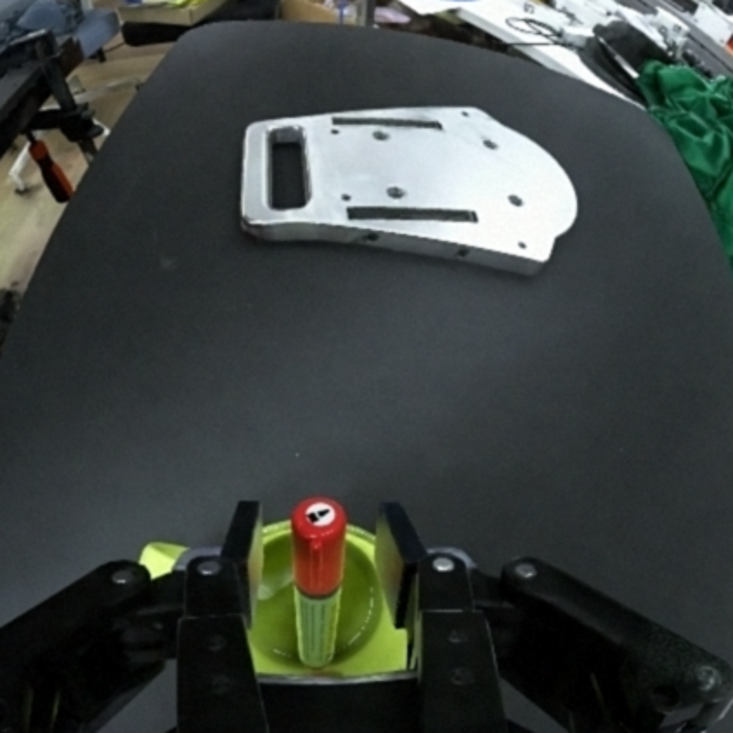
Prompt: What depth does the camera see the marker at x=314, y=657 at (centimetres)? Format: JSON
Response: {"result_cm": 17.2}

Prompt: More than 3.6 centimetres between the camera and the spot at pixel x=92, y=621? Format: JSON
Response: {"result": true}

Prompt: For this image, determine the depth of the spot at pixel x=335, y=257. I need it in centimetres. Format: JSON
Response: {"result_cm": 29.9}

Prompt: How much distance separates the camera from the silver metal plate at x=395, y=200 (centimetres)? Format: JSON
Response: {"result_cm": 30.1}

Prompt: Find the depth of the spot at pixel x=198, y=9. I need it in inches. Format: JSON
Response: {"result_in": 35.4}

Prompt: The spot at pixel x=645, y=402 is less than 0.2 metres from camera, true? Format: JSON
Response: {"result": false}

